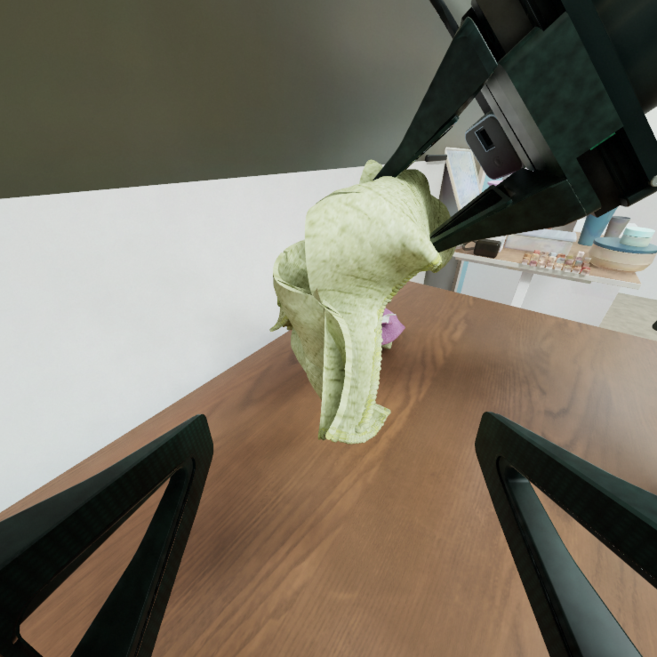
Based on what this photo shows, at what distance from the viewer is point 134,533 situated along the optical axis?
0.338 m

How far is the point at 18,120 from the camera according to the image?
0.274 metres

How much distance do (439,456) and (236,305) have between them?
0.435m

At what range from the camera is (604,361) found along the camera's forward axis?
594mm

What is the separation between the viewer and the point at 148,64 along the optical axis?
0.335 m

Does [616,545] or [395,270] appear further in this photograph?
[395,270]

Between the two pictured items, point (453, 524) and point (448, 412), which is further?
point (448, 412)

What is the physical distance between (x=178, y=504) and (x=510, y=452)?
0.301 feet

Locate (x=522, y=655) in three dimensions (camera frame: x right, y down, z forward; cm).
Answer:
(17.1, 28.8, 25.4)

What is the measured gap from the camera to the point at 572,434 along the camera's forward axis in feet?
1.458

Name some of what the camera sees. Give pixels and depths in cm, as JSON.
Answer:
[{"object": "small round container", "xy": [643, 236], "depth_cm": 96.9}, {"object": "light green cloth", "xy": [346, 240], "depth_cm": 11.9}, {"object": "dark case", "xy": [491, 252], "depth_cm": 115.2}, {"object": "blue bowl lid", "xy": [609, 245], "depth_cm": 100.5}, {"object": "big beige bowl", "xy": [620, 265], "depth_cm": 99.9}]

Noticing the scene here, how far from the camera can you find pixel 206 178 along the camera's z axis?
433mm

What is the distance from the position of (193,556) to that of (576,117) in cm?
46.1

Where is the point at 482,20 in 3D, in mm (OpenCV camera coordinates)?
(59, -118, 105)

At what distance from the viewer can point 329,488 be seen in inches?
14.92

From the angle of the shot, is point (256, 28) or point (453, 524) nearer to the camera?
point (453, 524)

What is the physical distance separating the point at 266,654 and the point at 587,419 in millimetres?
546

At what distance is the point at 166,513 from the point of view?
0.078 meters
